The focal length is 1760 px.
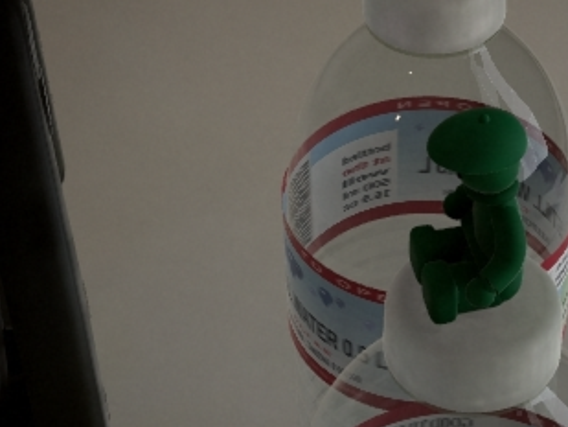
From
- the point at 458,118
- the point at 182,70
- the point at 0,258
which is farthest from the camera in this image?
the point at 182,70

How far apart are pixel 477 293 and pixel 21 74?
14.8 centimetres

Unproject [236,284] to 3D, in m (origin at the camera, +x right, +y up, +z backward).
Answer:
(-0.015, -0.022, -0.555)

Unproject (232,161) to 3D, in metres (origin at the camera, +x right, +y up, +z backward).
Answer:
(-0.017, 0.018, -0.599)

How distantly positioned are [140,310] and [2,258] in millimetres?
425

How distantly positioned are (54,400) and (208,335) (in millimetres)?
410

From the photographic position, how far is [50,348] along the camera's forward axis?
5.08 inches

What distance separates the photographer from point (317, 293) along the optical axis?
374 mm

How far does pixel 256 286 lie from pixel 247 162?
0.06 meters

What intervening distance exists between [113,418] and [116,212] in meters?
0.09

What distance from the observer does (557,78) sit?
0.62 meters

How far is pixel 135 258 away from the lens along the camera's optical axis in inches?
22.28

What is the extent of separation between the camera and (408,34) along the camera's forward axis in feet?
1.10

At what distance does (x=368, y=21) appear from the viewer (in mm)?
344

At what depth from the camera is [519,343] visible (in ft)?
0.88

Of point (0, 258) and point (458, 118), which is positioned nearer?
point (0, 258)

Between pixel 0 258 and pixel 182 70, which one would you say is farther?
pixel 182 70

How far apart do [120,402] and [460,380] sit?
0.876 ft

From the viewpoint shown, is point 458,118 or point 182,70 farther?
point 182,70

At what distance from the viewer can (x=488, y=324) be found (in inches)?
10.62

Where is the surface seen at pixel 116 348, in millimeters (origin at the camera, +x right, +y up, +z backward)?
(-51, -41, -538)

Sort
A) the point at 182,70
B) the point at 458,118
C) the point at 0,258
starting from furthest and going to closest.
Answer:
the point at 182,70
the point at 458,118
the point at 0,258

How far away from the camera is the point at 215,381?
20.70 inches
